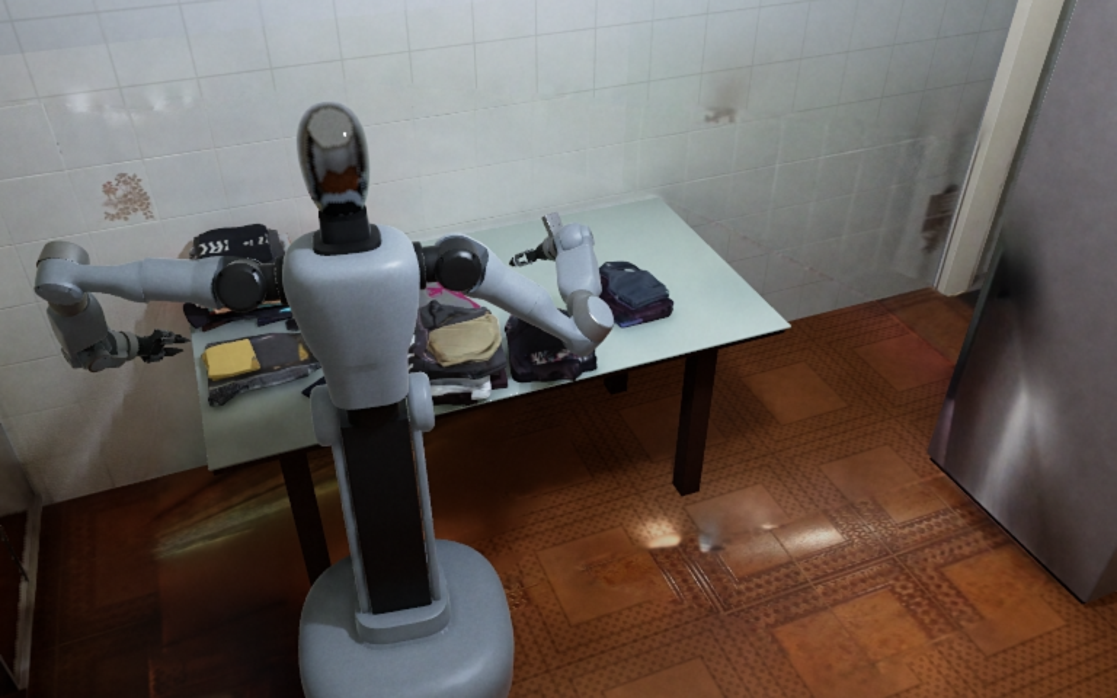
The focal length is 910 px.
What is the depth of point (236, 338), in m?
2.63
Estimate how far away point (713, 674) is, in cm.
259.7
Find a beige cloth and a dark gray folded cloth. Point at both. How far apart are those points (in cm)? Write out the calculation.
Beige cloth: pixel (469, 336), depth ≈ 243.1 cm
Dark gray folded cloth: pixel (281, 348), depth ≈ 257.3 cm
Offset in the image plane ≈ 54.4 cm
Depth offset = 257.3 − 243.1 = 14.2 cm
Straight-line distance = √(offset in the image plane² + depth offset²) = √(54.4² + 14.2²) = 56.2 cm
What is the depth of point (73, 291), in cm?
179.3
